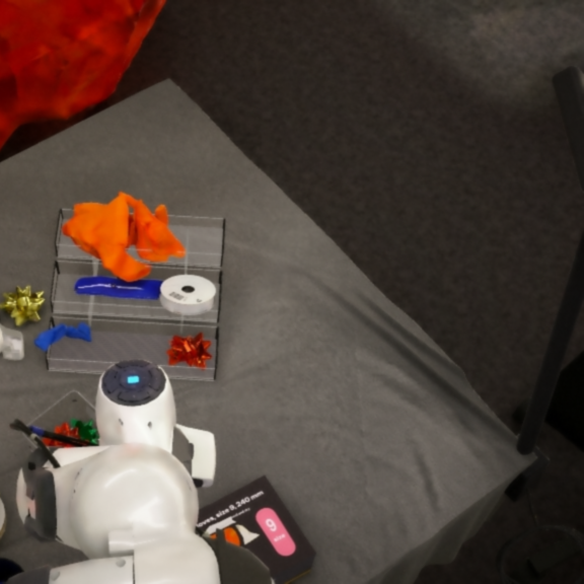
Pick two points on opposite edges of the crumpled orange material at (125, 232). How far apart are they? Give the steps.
Real size ≈ 13.4 cm
Opposite edges: (87, 251), (167, 214)
Size in the image = √((167 - 87)² + (251 - 214)²) = 88 px
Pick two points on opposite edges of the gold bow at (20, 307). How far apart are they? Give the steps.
Real size ≈ 5.7 cm
Opposite edges: (15, 321), (29, 287)
Size in the image = √((29 - 15)² + (321 - 287)²) = 37 px
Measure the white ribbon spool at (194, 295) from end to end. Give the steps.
Real size ≈ 7.9 cm
Opposite edges: (161, 295), (214, 295)
Size in the image = 214 - 161 = 53 px
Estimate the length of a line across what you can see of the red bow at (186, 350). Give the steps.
Real size ≈ 5.7 cm
Opposite edges: (168, 350), (206, 350)
Size in the image = 206 - 168 = 38 px
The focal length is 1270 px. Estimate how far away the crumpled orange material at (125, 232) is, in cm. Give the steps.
Depth = focal length · real size / size in the image = 1270 · 13.4 / 88 = 193.4 cm
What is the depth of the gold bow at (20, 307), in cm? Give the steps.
Depth = focal length · real size / size in the image = 1270 · 5.7 / 37 = 195.6 cm
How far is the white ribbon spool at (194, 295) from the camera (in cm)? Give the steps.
Depth = focal length · real size / size in the image = 1270 · 7.9 / 53 = 189.3 cm
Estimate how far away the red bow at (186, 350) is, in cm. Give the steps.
Depth = focal length · real size / size in the image = 1270 · 5.7 / 38 = 190.5 cm
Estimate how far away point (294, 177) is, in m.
3.06
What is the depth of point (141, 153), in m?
2.14
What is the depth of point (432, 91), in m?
3.23
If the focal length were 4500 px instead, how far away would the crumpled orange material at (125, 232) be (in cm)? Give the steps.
Depth = focal length · real size / size in the image = 4500 · 13.4 / 88 = 685.2 cm
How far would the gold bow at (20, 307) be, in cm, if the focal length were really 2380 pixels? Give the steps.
Depth = focal length · real size / size in the image = 2380 · 5.7 / 37 = 366.6 cm
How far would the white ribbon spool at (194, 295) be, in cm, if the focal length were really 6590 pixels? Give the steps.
Depth = focal length · real size / size in the image = 6590 · 7.9 / 53 = 982.3 cm
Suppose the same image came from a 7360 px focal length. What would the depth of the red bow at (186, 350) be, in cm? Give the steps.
Depth = focal length · real size / size in the image = 7360 · 5.7 / 38 = 1104.0 cm
